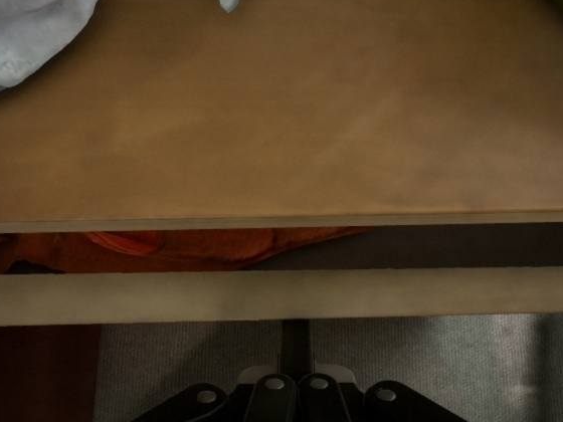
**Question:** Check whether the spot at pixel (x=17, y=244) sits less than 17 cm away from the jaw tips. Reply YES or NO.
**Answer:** NO

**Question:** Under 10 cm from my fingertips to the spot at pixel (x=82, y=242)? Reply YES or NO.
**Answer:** NO

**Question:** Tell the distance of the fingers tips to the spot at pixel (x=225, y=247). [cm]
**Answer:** 13

